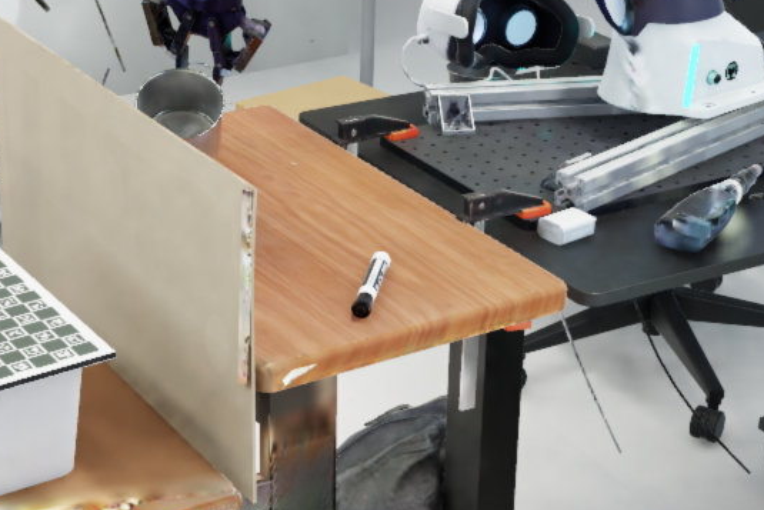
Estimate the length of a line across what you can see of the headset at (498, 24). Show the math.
Real size: about 21.9 cm
Opposite edges: (416, 24), (593, 24)
Size in pixels = 593 - 416 = 177 px
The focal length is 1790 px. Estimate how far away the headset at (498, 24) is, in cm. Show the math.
Distance = focal length * real size / size in pixels = 1790 * 21.9 / 177 = 221.5 cm
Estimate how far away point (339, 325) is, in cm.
165.8
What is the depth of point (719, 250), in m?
1.87
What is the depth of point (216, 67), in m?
1.93
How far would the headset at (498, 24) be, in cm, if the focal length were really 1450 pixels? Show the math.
Distance = focal length * real size / size in pixels = 1450 * 21.9 / 177 = 179.4 cm
